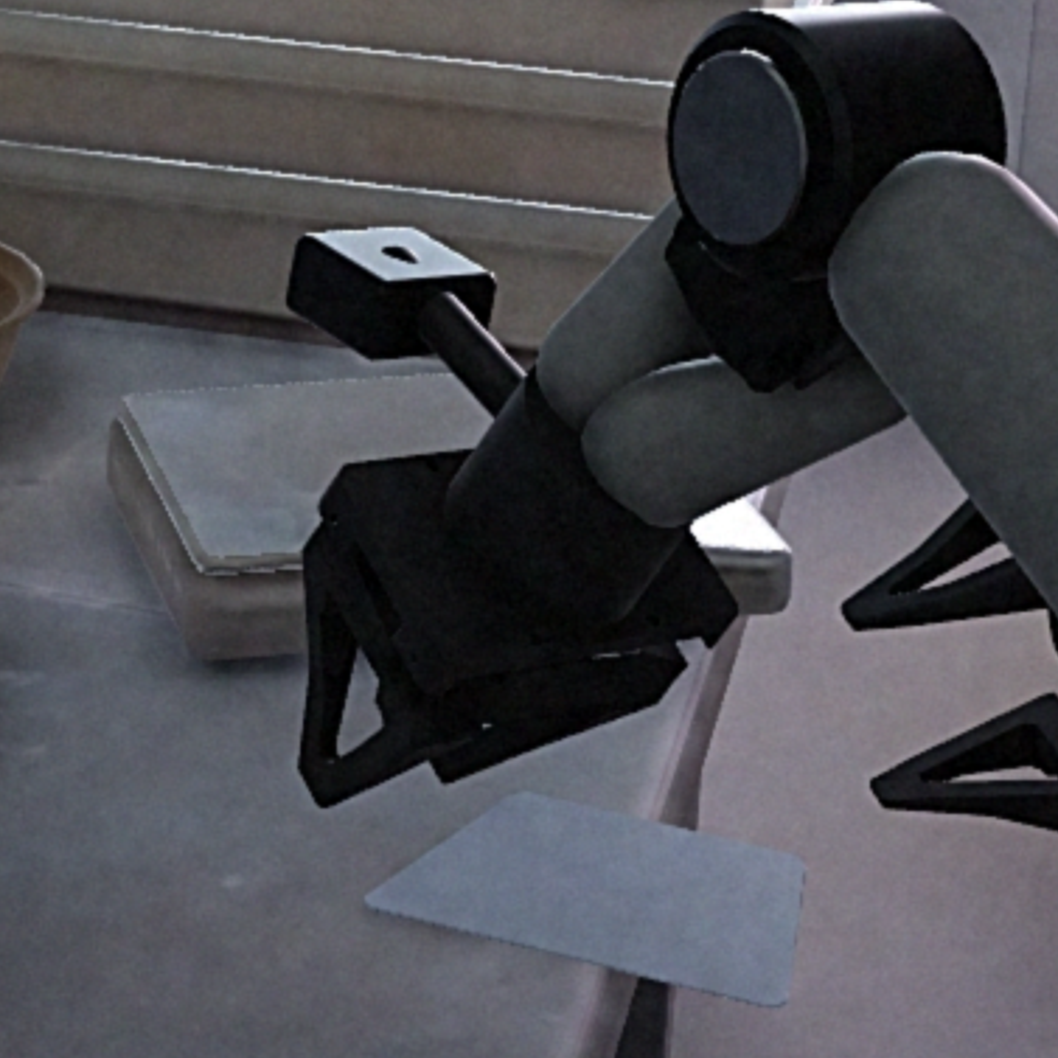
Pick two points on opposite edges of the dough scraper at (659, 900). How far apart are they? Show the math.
True span ≈ 11.5 cm
Edges: (438, 845), (796, 935)
Span in pixels = sqrt((796 - 438)^2 + (935 - 845)^2) = 369 px
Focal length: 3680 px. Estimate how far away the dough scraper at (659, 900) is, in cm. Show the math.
Distance = focal length * true span / span in pixels = 3680 * 11.5 / 369 = 114.7 cm
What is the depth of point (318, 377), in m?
1.51
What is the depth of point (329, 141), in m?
1.50
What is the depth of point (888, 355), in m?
0.83
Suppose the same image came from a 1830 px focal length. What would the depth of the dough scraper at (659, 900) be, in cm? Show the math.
Distance = focal length * true span / span in pixels = 1830 * 11.5 / 369 = 57.0 cm
